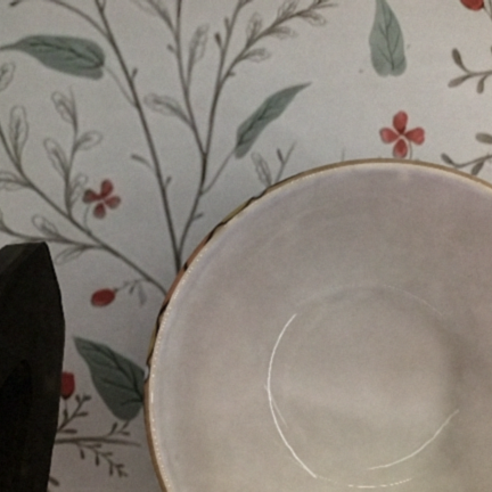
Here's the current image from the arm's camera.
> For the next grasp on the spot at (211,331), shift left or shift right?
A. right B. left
B
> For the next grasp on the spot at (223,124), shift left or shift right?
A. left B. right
A
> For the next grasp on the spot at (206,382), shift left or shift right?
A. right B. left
B
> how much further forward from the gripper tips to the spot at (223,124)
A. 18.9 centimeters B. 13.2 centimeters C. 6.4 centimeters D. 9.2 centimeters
A
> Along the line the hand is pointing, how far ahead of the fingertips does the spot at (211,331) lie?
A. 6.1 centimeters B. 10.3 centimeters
B
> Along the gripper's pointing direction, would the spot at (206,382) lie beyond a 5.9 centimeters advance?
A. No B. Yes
B
